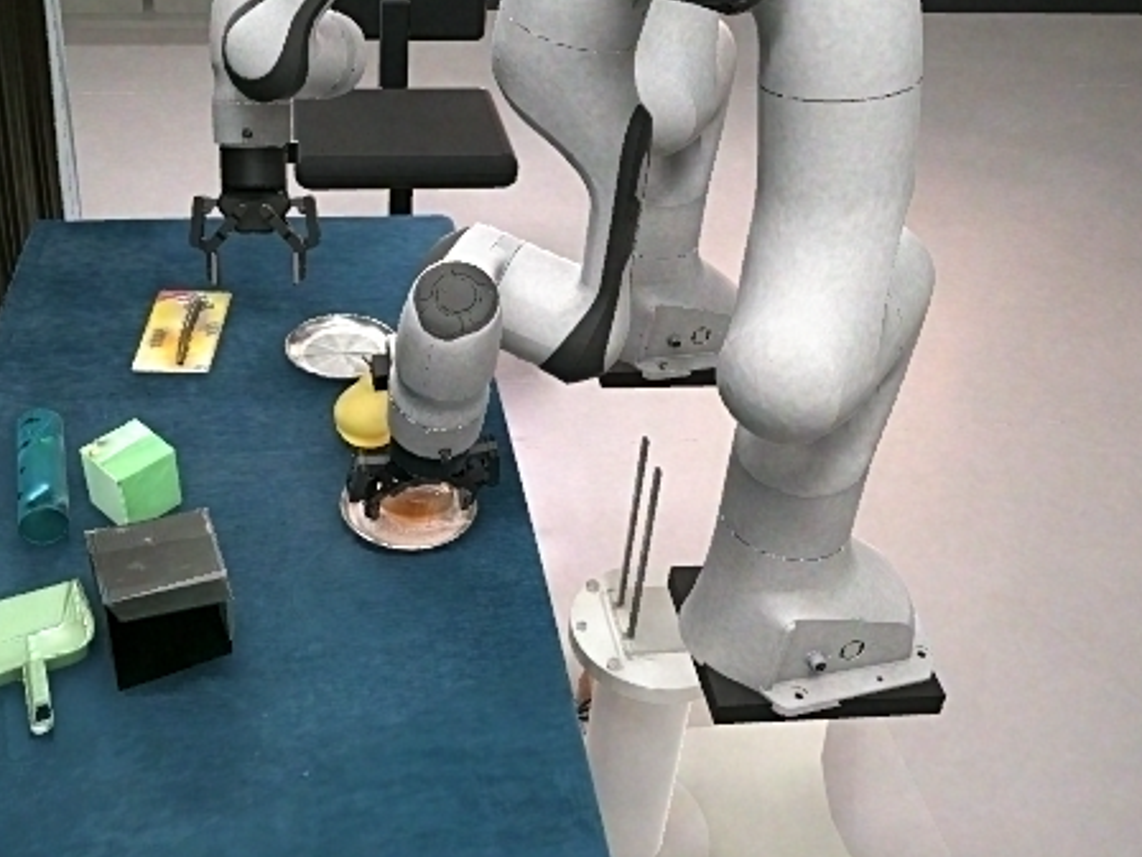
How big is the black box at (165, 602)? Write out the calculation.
Real span ~ 13.3 cm
Edges: (149, 520), (179, 670)
Span in the image = sqrt((179 - 149)**2 + (670 - 520)**2) = 153 px
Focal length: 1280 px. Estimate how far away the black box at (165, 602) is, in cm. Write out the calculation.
Distance = focal length * real span / span in the image = 1280 * 13.3 / 153 = 111.3 cm
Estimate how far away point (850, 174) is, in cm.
87.0
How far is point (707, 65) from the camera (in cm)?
131.6
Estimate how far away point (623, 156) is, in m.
0.99
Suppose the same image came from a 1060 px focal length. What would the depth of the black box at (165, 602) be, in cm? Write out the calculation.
Distance = focal length * real span / span in the image = 1060 * 13.3 / 153 = 92.1 cm
